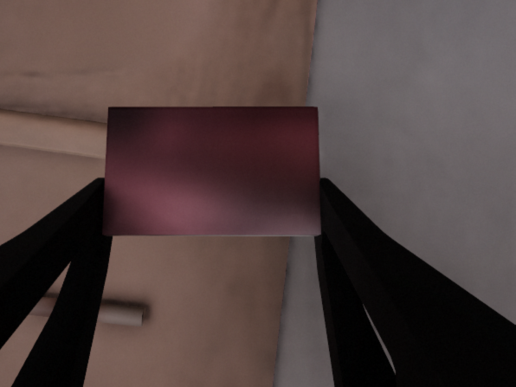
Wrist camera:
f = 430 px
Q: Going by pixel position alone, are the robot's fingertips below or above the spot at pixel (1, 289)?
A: above
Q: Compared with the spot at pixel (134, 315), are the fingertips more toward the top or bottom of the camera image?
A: top
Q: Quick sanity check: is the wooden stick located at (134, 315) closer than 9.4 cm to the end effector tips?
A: no
